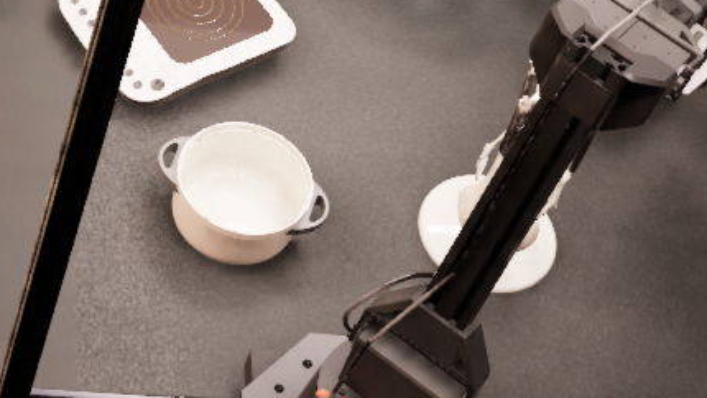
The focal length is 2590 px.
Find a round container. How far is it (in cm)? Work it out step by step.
Pixel: (260, 206)
Opposite edges: (221, 123), (267, 258)
Span in the image = √((267 − 221)² + (258 − 123)²) = 143 px
Real span ≈ 12.4 cm
Distance from the camera = focal length × real span ÷ span in the image = 2590 × 12.4 ÷ 143 = 224.6 cm
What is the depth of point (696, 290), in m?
2.268
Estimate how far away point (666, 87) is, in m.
1.784
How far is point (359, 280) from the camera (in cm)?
221.2
